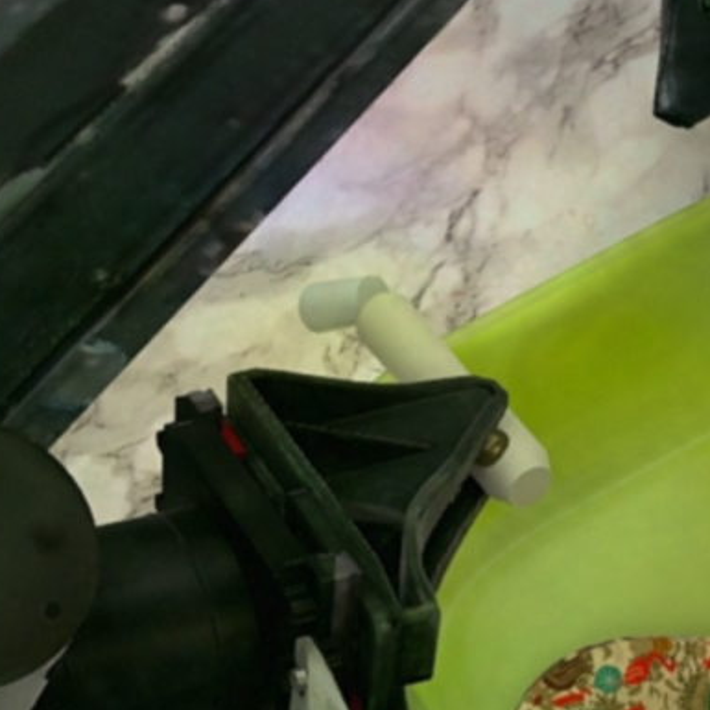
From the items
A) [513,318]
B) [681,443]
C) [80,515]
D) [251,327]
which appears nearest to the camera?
[80,515]

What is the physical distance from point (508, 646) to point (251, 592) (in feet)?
0.871

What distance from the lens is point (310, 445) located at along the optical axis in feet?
1.808

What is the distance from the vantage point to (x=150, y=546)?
0.509 m

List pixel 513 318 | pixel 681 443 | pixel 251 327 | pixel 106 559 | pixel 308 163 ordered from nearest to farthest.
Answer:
pixel 106 559 < pixel 513 318 < pixel 681 443 < pixel 251 327 < pixel 308 163

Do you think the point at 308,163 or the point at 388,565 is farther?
the point at 308,163

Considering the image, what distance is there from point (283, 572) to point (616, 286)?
0.310 metres

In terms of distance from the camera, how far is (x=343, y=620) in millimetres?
488

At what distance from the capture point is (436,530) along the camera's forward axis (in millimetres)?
582

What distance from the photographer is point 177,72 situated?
3.091ft

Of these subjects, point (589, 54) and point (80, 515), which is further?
point (589, 54)

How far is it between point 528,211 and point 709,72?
17.0cm

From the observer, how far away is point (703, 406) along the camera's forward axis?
806 mm

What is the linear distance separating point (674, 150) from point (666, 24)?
17.2 centimetres

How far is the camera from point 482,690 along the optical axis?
0.745 metres

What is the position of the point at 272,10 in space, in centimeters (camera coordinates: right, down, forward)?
(-3.7, -15.5, 96.3)

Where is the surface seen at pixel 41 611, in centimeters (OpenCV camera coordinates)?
(-6.1, 4.9, 41.6)

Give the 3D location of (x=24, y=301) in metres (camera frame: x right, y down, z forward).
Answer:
(-0.133, -0.022, 0.867)

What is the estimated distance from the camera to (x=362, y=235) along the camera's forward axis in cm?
88.0

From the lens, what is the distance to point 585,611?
761 mm

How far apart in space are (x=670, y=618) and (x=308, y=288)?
0.193m

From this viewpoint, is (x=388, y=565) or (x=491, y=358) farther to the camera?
(x=491, y=358)

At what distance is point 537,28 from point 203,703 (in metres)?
0.510
